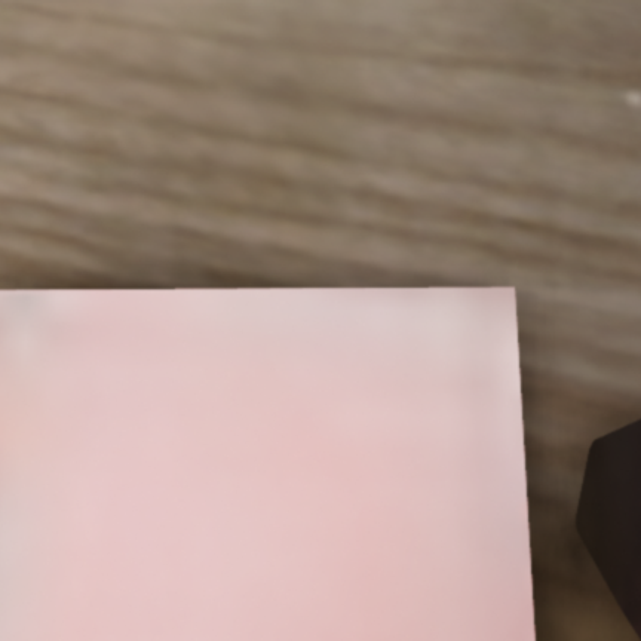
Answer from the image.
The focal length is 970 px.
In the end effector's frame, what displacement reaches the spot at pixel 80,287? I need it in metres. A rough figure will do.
Left: 0.02m, up: 0.01m, forward: 0.02m.
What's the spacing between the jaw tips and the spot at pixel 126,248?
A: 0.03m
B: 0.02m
A
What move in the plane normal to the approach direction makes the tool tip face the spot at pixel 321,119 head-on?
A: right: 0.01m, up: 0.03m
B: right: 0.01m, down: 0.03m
A
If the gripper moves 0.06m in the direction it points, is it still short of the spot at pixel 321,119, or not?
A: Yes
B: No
B
